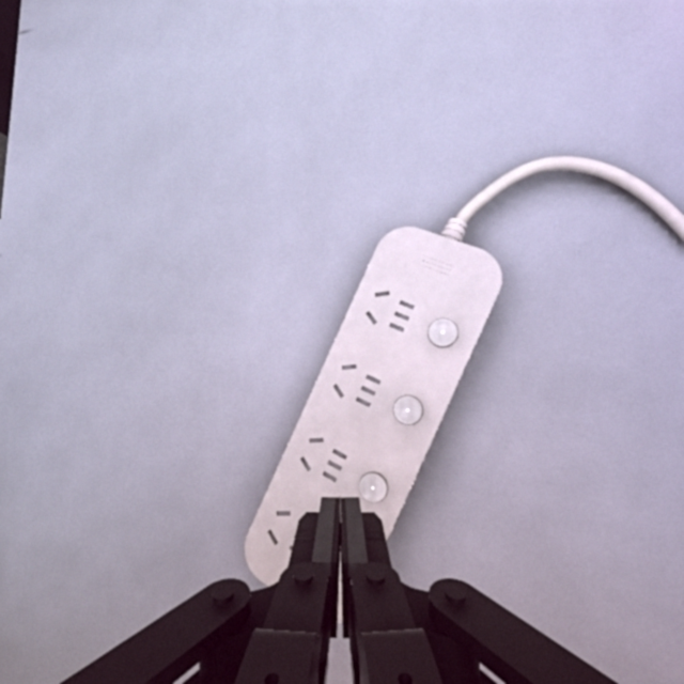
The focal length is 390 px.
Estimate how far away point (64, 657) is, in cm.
26.2
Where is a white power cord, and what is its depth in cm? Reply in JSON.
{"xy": [496, 189], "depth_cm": 21.0}
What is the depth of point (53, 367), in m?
0.291
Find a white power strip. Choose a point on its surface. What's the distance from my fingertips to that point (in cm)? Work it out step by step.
Where the fingertips would meet: at (340, 533), depth ≈ 13.3 cm
White power strip: at (402, 330), depth ≈ 20.1 cm
Ahead = object depth − fingertip depth = 20.1 − 13.3 = 6.8 cm
Right of the fingertips ≈ 3.2 cm
Down from the fingertips ≈ -7.2 cm
Total distance = √(ahead² + right² + down²) = √(6.8² + 3.2² + (-7.2)²) = 10.4 cm
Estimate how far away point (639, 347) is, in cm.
20.2
